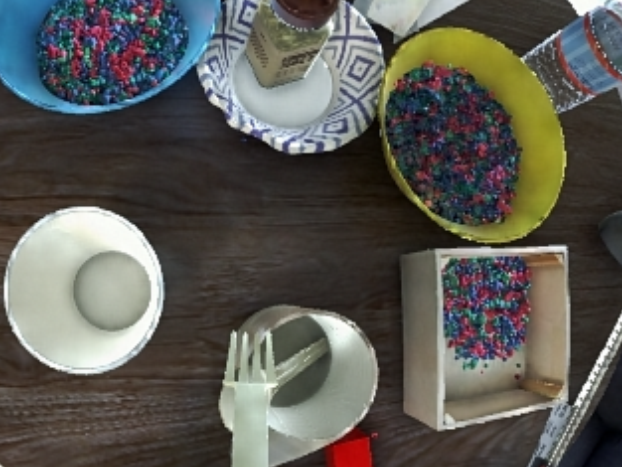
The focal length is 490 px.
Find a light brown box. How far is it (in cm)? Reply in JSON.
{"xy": [469, 370], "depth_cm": 38.4}
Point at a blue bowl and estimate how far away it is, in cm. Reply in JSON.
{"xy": [112, 48], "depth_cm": 34.7}
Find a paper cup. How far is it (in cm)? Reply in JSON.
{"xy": [106, 267], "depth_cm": 34.8}
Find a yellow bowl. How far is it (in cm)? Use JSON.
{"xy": [448, 96], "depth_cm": 37.6}
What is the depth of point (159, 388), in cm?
35.7
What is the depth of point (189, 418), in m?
0.36
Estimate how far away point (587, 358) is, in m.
0.41
